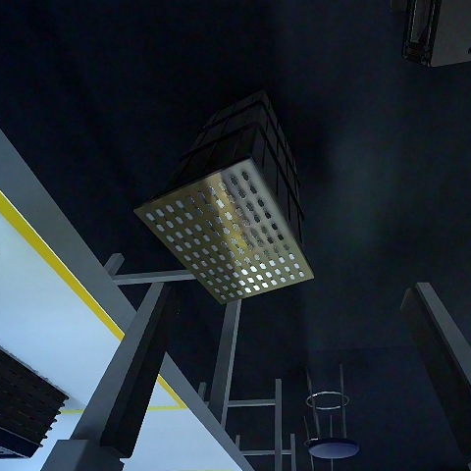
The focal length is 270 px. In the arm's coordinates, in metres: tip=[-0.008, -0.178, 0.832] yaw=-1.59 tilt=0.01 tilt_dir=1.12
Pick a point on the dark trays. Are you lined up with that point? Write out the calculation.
Dark trays: pixel (30, 395)
Where the gripper would land: (280, 51)
Error right in the image ≈ -0.302 m
Error up in the image ≈ -0.279 m
Image right, in the arm's axes = (cos(yaw), sin(yaw)) = (cos(-1.59), sin(-1.59)) = (-0.019, -1.000)
Image up, in the arm's axes = (-sin(yaw), cos(yaw)) = (1.000, -0.019)
Move = error right × image right + error up × image up = -0.302 × (-0.019, -1.000) + (-0.279) × (1.000, -0.019) = (-0.273, 0.307) m
Goal = tip + move = (-0.008, -0.178) + (-0.273, 0.307) = (-0.281, 0.129) m
Length of the move = √((-0.273)² + 0.307²) = 0.411 m
Lined up (within 0.02 m)? 0.411 ≥ 0.02, so no
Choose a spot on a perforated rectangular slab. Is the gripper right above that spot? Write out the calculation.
Perforated rectangular slab: pixel (209, 234)
Where the gripper would land: (280, 51)
Error right in the image ≈ -0.127 m
Error up in the image ≈ -0.225 m
Image right, in the arm's axes = (cos(yaw), sin(yaw)) = (cos(-1.59), sin(-1.59)) = (-0.019, -1.000)
Image up, in the arm's axes = (-sin(yaw), cos(yaw)) = (1.000, -0.019)
Move = error right × image right + error up × image up = -0.127 × (-0.019, -1.000) + (-0.225) × (1.000, -0.019) = (-0.223, 0.131) m
Goal = tip + move = (-0.008, -0.178) + (-0.223, 0.131) = (-0.231, -0.047) m
Length of the move = √((-0.223)² + 0.131²) = 0.259 m
Lined up (within 0.02 m)? 0.259 ≥ 0.02, so no
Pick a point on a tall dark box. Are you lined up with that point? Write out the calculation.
Tall dark box: pixel (254, 137)
Where the gripper would land: (280, 51)
Error right in the image ≈ -0.047 m
Error up in the image ≈ -0.093 m
Image right, in the arm's axes = (cos(yaw), sin(yaw)) = (cos(-1.59), sin(-1.59)) = (-0.019, -1.000)
Image up, in the arm's axes = (-sin(yaw), cos(yaw)) = (1.000, -0.019)
Move = error right × image right + error up × image up = -0.047 × (-0.019, -1.000) + (-0.093) × (1.000, -0.019) = (-0.092, 0.049) m
Goal = tip + move = (-0.008, -0.178) + (-0.092, 0.049) = (-0.100, -0.129) m
Length of the move = √((-0.092)² + 0.049²) = 0.104 m
Lined up (within 0.02 m)? 0.104 ≥ 0.02, so no
